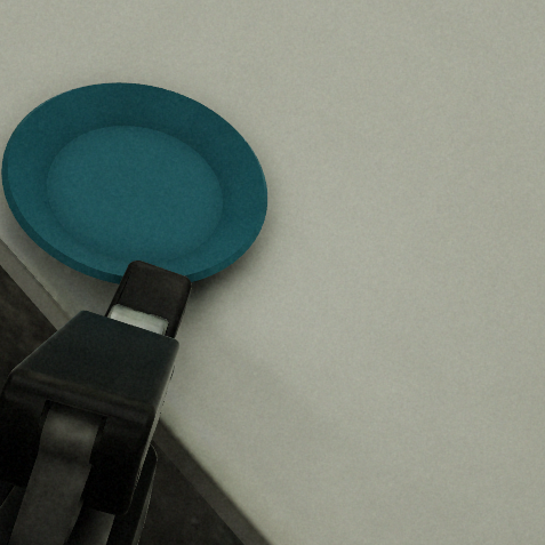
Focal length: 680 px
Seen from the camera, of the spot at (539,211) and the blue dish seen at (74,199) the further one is the spot at (539,211).
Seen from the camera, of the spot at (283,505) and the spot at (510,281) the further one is the spot at (510,281).
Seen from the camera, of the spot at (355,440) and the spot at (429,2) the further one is the spot at (429,2).
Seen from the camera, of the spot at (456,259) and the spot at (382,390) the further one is the spot at (456,259).
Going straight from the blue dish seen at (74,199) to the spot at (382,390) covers 0.129 m.
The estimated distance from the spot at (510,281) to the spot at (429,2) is 0.178 m.
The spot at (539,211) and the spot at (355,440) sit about 0.147 m from each other.
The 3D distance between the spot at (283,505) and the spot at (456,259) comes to 0.125 m.
